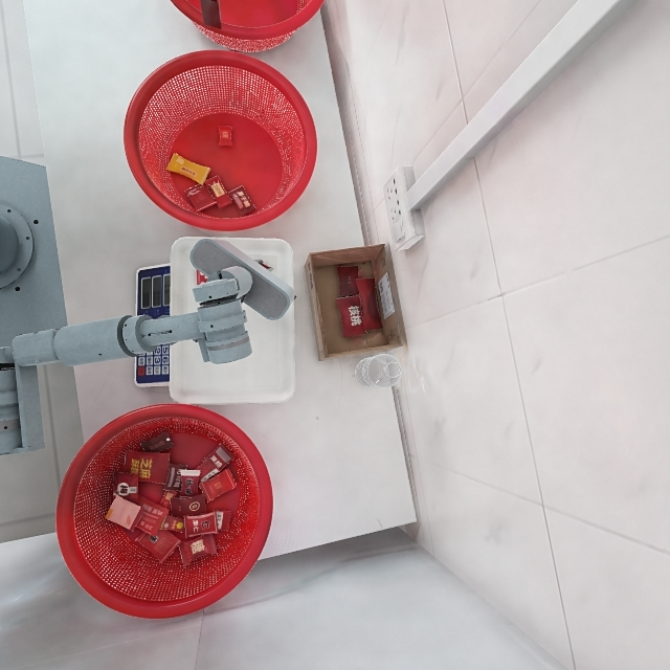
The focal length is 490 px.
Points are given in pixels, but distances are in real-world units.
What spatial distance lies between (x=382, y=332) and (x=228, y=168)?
46.9 cm

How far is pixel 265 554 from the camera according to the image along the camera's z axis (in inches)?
37.33

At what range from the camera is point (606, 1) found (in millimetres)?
368

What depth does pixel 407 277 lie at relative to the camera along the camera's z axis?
882mm

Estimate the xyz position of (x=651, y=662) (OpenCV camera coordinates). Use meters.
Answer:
(0.291, 0.301, 0.447)

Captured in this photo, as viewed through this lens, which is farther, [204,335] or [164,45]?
[164,45]

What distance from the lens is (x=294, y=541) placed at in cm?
95.9

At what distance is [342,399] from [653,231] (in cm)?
70.1

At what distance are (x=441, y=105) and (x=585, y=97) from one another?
280 mm

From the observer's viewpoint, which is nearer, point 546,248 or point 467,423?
point 546,248

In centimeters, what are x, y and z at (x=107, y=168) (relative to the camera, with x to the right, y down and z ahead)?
(-45.8, -33.6, 97.9)

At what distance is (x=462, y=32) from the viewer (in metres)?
0.595

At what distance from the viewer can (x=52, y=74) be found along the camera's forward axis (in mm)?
981

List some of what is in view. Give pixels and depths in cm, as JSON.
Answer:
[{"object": "yellow candy packet", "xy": [199, 175], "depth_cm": 98.8}, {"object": "red basket", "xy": [260, 159], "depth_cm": 102.2}, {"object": "white wall socket", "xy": [403, 229], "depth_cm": 79.8}, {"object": "brown box", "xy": [319, 270], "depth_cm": 102.0}, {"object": "big red packet", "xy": [157, 471], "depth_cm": 90.9}]

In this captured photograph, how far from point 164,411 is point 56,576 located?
24.42 inches

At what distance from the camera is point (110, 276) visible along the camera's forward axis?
0.957 meters

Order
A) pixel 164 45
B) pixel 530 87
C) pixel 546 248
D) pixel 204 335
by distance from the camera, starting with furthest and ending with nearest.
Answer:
1. pixel 164 45
2. pixel 204 335
3. pixel 546 248
4. pixel 530 87

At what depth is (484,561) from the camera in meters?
0.751
